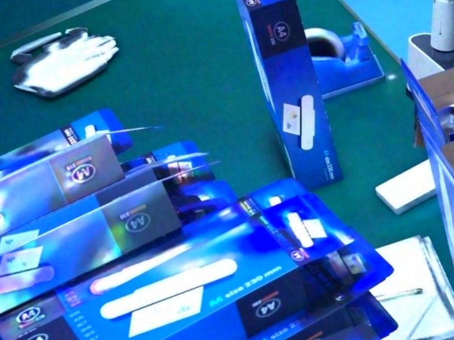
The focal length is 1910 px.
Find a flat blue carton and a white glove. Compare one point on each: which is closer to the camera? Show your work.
Flat blue carton: pixel (237, 261), depth ≈ 237.0 cm
White glove: pixel (40, 75), depth ≈ 334.6 cm
Depths: 237.0 < 334.6
Closer to the camera: flat blue carton
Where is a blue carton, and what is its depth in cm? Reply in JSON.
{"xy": [289, 51], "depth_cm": 281.5}
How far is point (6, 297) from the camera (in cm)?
248.1
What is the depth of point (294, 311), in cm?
237.2
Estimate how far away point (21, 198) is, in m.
2.651
